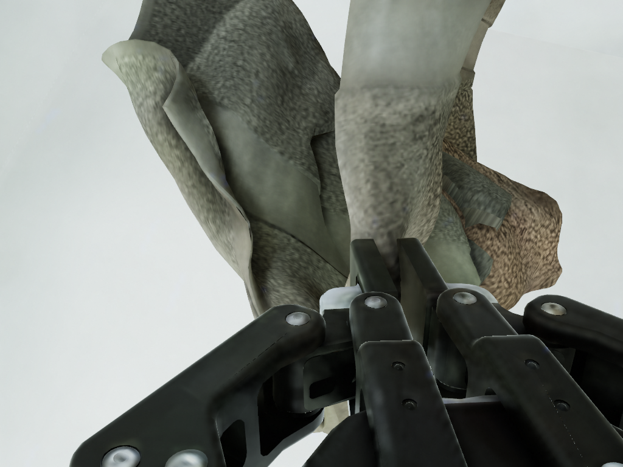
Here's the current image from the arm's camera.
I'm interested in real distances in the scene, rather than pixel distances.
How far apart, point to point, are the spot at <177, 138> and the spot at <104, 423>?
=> approx. 0.742 m
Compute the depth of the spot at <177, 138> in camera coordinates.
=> approx. 0.222 m
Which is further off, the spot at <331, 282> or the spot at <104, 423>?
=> the spot at <104, 423>
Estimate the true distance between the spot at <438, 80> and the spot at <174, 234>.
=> approx. 0.867 m
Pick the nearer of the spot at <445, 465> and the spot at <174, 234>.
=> the spot at <445, 465>
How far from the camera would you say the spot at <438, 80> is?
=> approx. 0.186 m
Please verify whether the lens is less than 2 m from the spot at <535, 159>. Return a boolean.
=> true
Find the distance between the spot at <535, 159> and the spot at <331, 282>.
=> approx. 1.043 m
